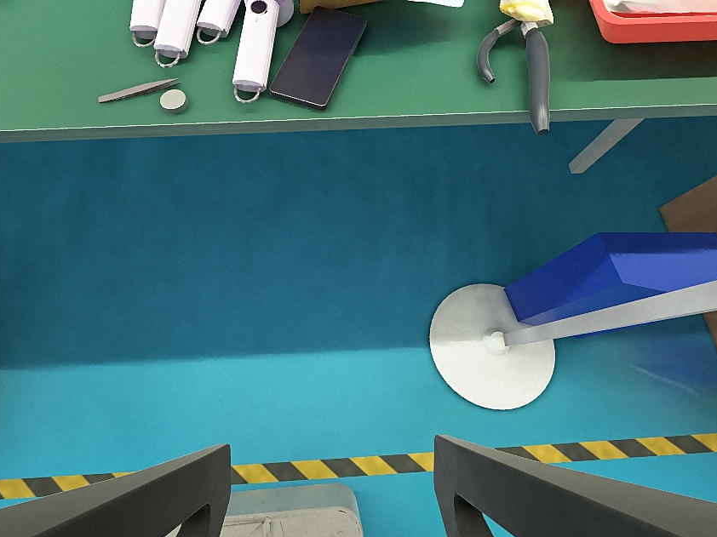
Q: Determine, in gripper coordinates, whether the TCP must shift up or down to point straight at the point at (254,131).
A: up
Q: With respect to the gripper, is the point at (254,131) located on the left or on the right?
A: left
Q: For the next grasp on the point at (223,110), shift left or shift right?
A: left
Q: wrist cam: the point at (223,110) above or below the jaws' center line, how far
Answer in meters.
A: up: 0.23 metres
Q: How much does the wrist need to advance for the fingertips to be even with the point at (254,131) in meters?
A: ~0.34 metres
